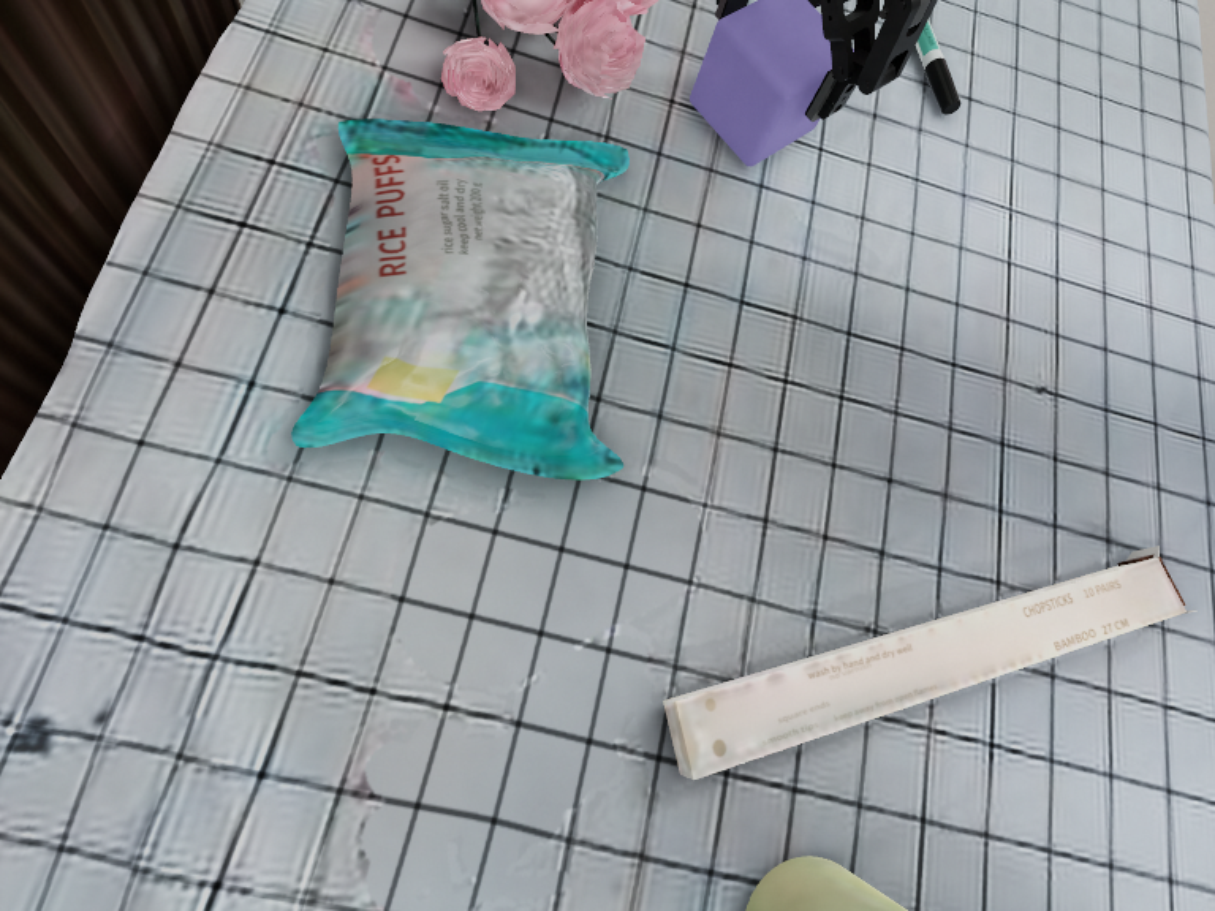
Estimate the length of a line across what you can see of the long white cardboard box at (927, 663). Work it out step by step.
Actual size ≈ 3.8 cm
Opposite edges: (915, 626), (938, 695)
Apparent size = √((938 - 915)² + (695 - 626)²) = 73 px
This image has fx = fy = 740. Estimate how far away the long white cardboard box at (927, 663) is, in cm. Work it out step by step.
Distance from the camera = focal length × actual size / apparent size = 740 × 3.8 / 73 = 38.5 cm
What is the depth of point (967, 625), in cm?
41.9
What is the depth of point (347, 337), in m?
0.409
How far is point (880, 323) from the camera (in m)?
0.503
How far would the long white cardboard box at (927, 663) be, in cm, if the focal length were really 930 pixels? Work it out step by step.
Distance from the camera = focal length × actual size / apparent size = 930 × 3.8 / 73 = 48.4 cm
